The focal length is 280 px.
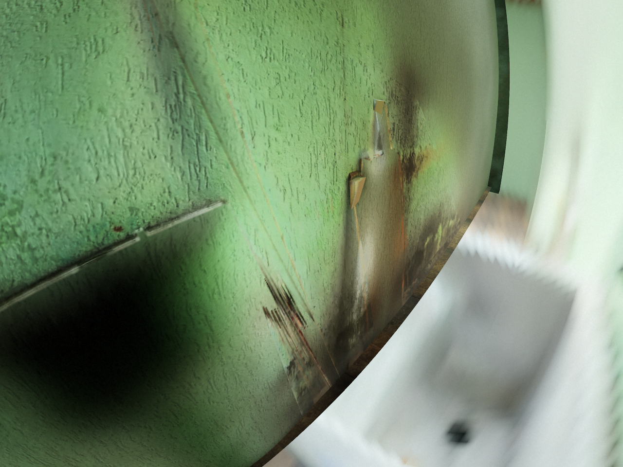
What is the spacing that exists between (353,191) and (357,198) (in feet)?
0.118

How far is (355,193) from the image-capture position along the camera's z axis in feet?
2.069

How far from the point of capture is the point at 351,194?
638 mm

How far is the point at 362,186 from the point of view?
2.127 feet

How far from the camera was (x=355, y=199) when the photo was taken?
25.56 inches

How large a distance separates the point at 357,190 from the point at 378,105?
0.225 metres

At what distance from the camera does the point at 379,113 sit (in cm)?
63.9

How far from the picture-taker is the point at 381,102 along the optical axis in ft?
2.024

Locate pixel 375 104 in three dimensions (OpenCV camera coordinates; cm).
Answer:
(15.2, -31.0, 60.5)

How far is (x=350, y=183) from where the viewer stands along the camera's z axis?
0.623 m

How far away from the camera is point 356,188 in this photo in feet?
2.041

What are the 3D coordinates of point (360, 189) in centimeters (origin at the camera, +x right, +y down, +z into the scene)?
(11.8, -10.4, 64.9)

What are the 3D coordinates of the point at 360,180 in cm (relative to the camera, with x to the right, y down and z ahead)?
(11.2, -12.0, 61.6)

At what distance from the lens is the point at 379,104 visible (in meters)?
0.618
